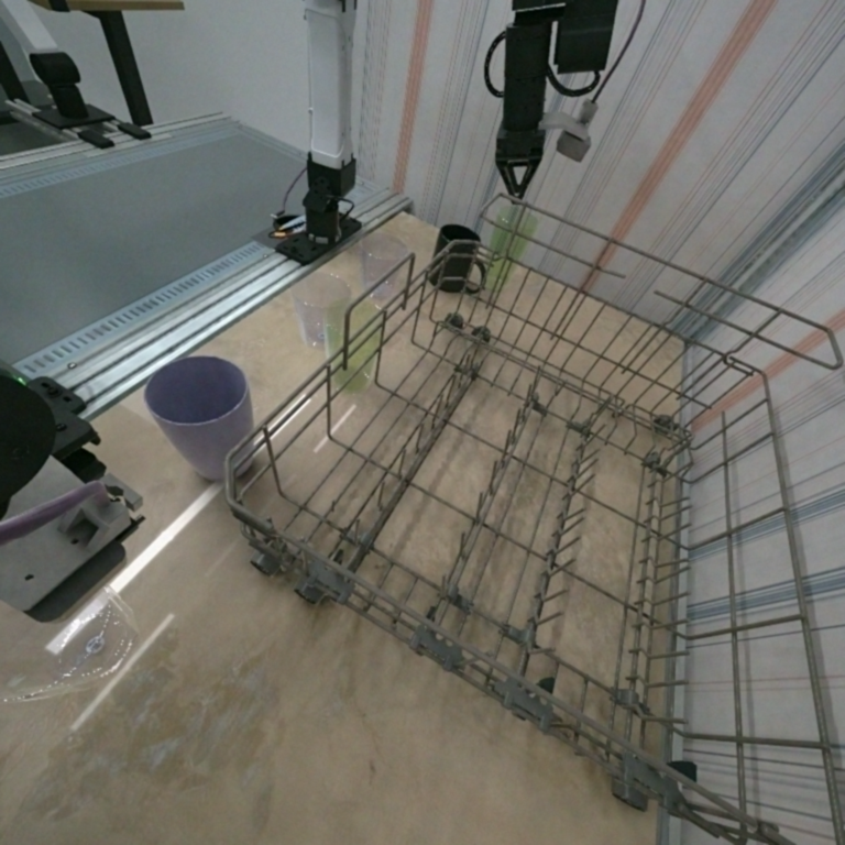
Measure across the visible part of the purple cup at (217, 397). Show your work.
True span: about 9.4 cm
Edges: (171, 444), (244, 371)
Span in pixels = sqrt((244 - 171)^2 + (444 - 371)^2) = 103 px
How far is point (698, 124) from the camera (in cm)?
65.7
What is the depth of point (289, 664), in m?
0.351
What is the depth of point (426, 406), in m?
0.569
